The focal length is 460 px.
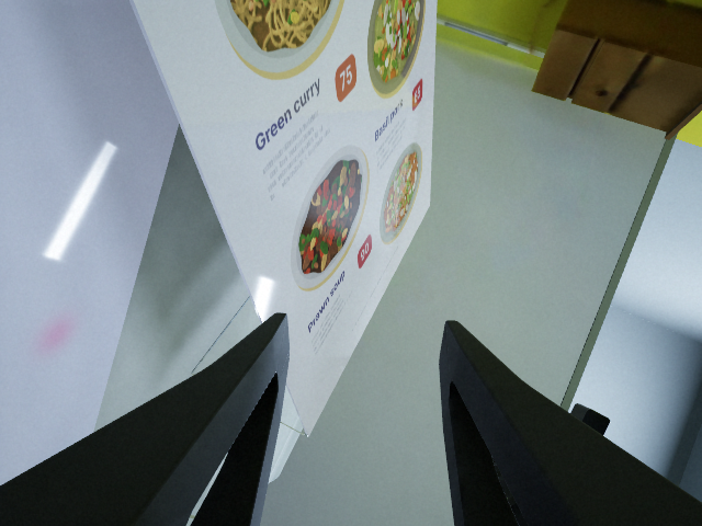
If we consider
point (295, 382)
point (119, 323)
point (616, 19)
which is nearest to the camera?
point (119, 323)

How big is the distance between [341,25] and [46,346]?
15.2 centimetres

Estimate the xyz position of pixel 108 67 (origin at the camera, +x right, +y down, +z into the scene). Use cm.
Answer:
(-6.6, -5.3, 12.6)

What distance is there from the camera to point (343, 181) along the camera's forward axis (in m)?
0.212

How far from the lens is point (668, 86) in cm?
96.1

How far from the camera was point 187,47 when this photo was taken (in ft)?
0.362

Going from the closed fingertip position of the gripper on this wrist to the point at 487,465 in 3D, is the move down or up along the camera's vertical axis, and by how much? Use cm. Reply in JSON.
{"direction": "down", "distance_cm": 2.3}

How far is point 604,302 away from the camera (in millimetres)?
1151

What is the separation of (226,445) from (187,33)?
0.305ft

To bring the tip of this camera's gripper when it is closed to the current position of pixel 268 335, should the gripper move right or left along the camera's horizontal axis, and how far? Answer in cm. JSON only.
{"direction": "left", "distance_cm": 2.1}

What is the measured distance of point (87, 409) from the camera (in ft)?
0.595

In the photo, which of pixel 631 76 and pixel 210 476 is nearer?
pixel 210 476

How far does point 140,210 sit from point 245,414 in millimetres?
110

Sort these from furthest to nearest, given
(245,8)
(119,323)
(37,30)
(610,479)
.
(119,323) > (245,8) > (37,30) > (610,479)

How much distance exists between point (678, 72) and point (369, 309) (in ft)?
3.214

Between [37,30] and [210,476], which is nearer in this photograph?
[210,476]

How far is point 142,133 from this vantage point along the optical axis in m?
0.148

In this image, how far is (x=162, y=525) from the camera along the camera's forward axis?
5.1 cm

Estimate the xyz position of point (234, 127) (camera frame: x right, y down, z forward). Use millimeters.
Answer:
(-34, -39, 133)

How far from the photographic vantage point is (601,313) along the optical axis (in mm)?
1148

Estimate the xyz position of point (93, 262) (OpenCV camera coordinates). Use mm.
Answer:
(-84, 0, 151)

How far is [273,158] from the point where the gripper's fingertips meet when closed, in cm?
7.3

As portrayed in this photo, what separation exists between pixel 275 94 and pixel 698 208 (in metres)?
1.899

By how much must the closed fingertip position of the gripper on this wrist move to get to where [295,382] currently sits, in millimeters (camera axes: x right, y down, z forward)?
(-30, 39, 103)

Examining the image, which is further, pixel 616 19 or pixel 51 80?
pixel 616 19

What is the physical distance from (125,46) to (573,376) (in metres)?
1.222

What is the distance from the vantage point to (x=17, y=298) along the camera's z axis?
0.129 meters
